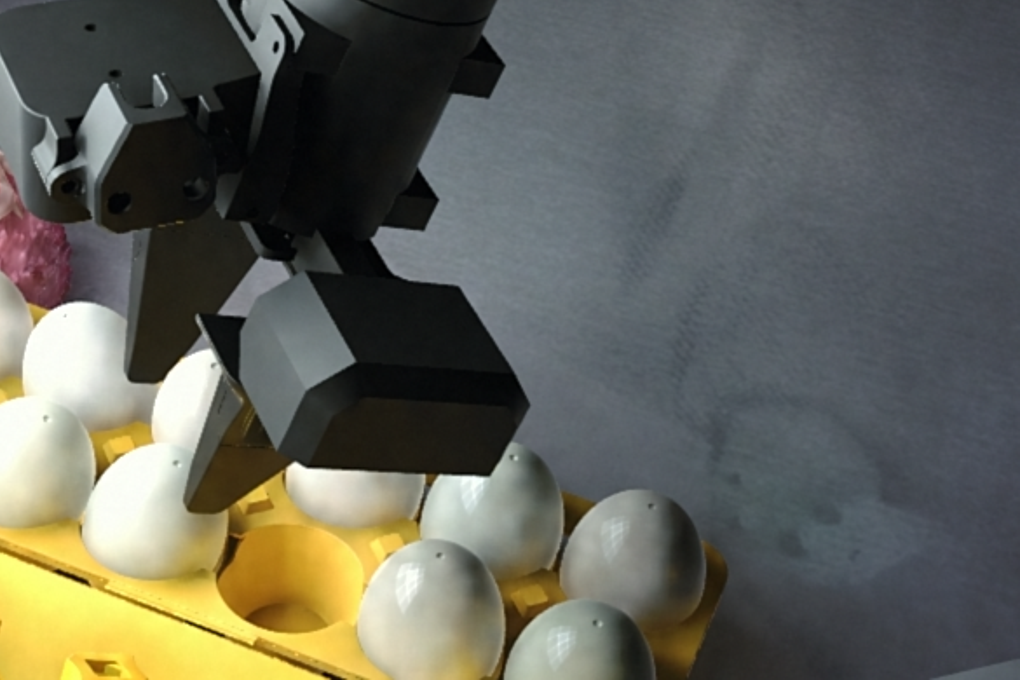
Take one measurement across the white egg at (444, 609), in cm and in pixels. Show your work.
Actual size ≈ 3.9 cm
Edges: (359, 609), (503, 609)
Size in pixels = 503 - 359 = 144 px
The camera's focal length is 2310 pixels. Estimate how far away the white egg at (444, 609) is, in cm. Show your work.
Distance from the camera = focal length · actual size / size in pixels = 2310 · 3.9 / 144 = 62.6 cm
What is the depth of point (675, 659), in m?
0.64
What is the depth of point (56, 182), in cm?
52.1
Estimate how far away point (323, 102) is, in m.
0.55
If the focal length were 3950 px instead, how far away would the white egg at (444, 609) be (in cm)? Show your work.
Distance from the camera = focal length · actual size / size in pixels = 3950 · 3.9 / 144 = 107.0 cm
